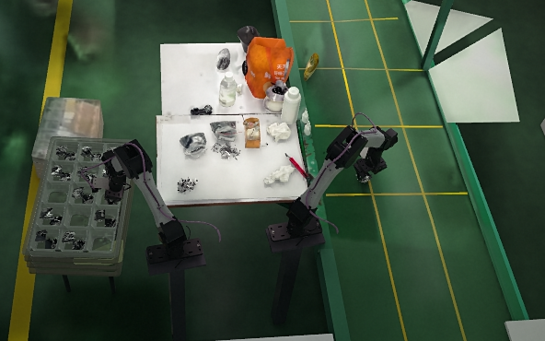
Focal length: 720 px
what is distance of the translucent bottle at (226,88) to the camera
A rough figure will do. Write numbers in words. Three hundred four centimetres.
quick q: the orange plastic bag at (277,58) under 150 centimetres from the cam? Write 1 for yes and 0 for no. 0
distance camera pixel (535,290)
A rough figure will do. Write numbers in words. Three hundred fifty-nine centimetres.
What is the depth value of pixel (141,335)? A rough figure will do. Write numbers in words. Three hundred twenty-five centimetres.
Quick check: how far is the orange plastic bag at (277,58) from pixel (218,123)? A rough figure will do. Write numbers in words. Thirty-seven centimetres.
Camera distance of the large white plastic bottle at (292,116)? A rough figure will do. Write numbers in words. Three hundred four centimetres.
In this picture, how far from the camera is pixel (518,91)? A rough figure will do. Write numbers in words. Four hundred thirty-seven centimetres.
